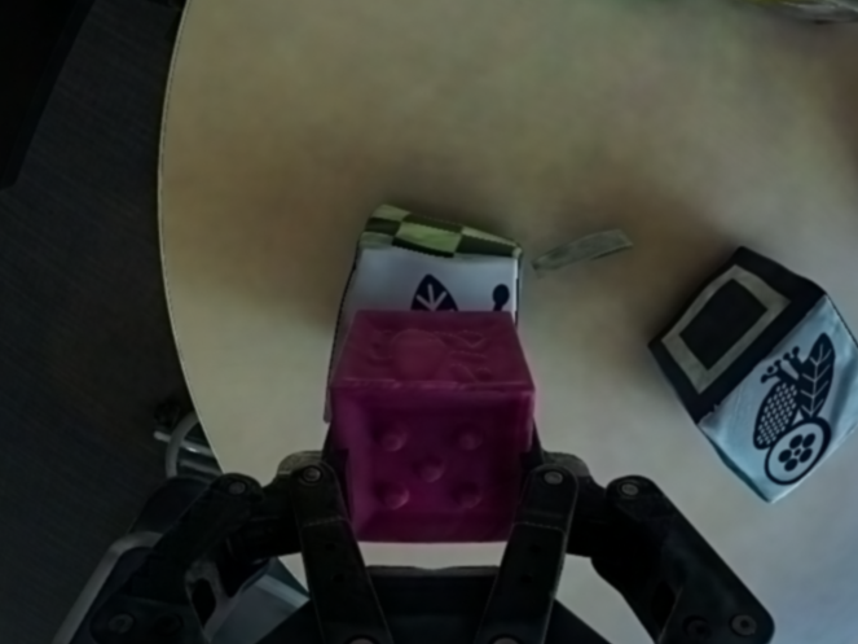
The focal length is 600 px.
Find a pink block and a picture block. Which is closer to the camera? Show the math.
Pink block: at (409, 412), depth ≈ 16.0 cm
Picture block: at (771, 363), depth ≈ 22.8 cm
Comparison: 16.0 < 22.8
Closer to the camera: pink block
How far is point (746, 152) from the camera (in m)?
0.271
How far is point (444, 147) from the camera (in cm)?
27.3
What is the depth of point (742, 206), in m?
0.282
